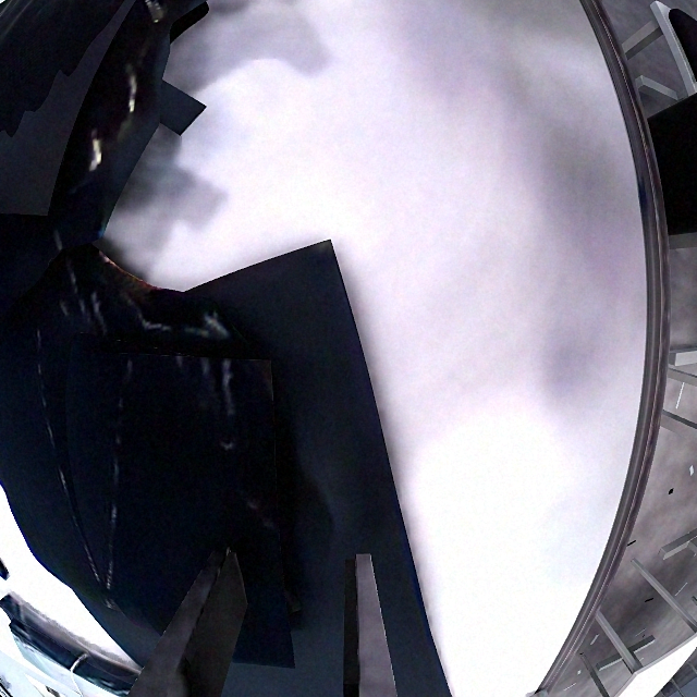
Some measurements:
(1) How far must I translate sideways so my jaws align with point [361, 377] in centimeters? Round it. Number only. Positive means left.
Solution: -2
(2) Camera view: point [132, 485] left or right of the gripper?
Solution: left
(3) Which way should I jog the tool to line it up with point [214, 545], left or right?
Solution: left
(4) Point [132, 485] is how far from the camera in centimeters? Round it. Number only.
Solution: 9
